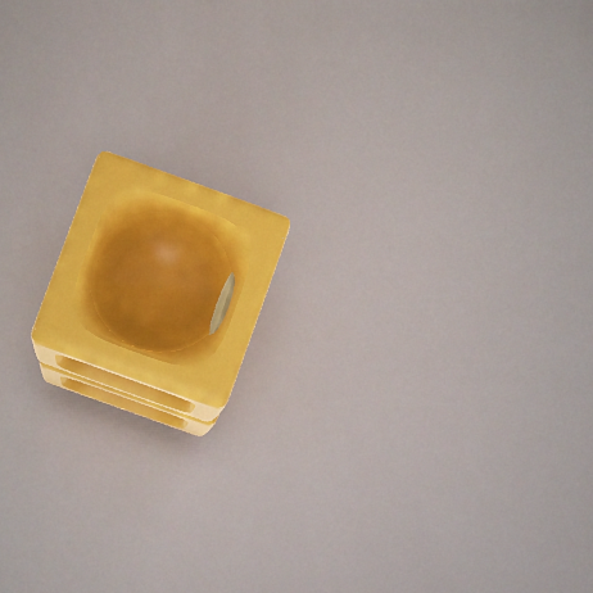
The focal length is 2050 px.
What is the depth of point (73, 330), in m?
0.434
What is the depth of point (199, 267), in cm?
44.9
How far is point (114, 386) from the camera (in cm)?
47.1
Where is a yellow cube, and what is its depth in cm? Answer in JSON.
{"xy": [126, 292], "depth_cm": 44.8}
